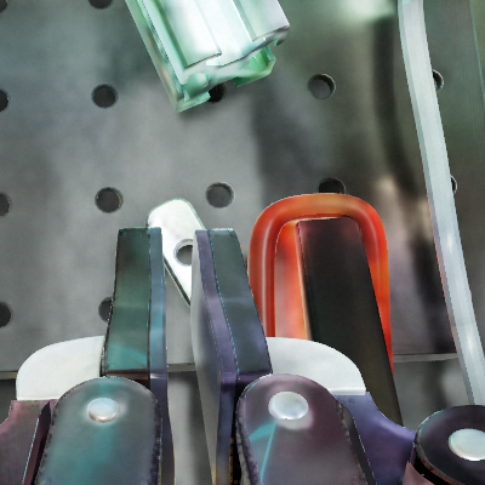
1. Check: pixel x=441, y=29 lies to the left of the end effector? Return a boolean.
False
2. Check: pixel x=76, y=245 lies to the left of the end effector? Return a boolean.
True
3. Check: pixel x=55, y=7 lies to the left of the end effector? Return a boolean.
True
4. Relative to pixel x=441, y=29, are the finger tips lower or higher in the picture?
Lower
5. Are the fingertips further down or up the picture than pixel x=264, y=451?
Up
